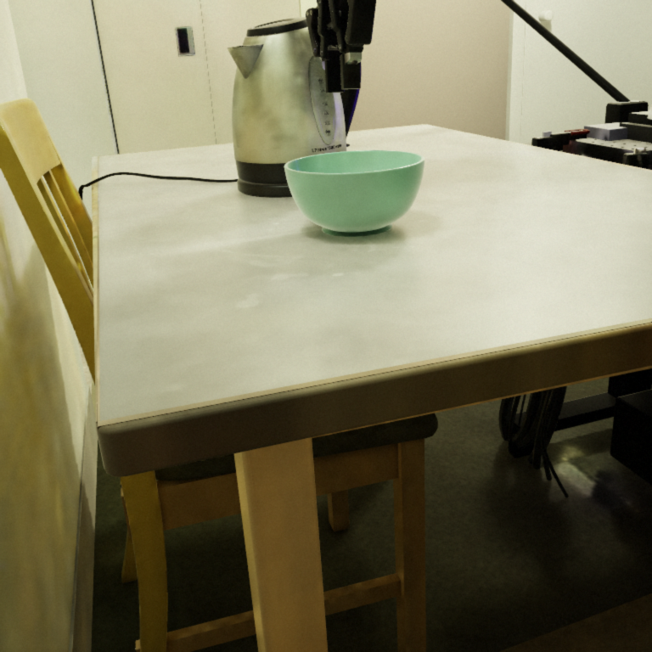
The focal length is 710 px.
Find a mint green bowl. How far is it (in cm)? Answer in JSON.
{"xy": [362, 186], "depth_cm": 69.5}
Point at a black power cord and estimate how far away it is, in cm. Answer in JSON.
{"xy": [205, 180], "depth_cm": 109.8}
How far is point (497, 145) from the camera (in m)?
1.284
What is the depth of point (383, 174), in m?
0.694
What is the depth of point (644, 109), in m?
1.417
